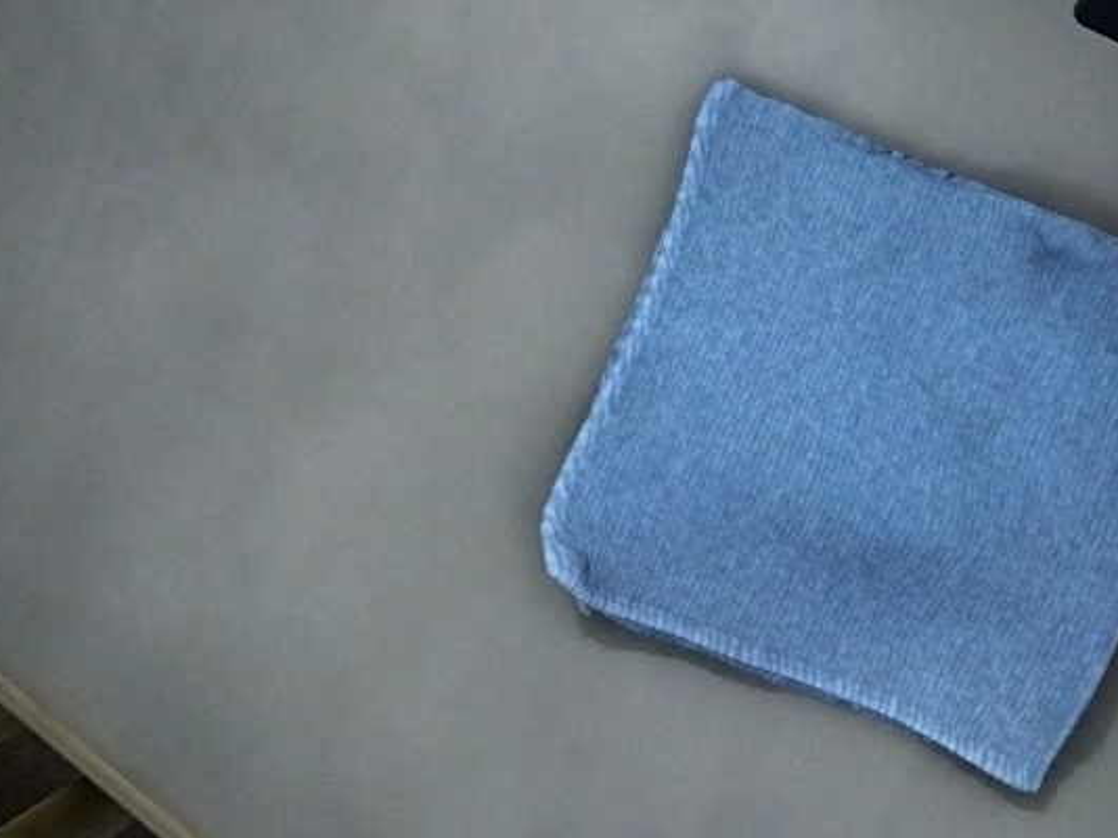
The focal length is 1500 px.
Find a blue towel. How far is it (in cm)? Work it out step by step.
Position in the image: (834, 340)
Edges: (785, 686), (987, 186)
Span in pixels = √((987 - 785)² + (686 - 186)²) = 539 px
True span ≈ 14.4 cm
Depth = focal length · true span / span in pixels = 1500 · 14.4 / 539 = 40.1 cm
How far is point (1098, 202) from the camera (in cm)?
40.4
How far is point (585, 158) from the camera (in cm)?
42.0
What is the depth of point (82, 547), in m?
0.433
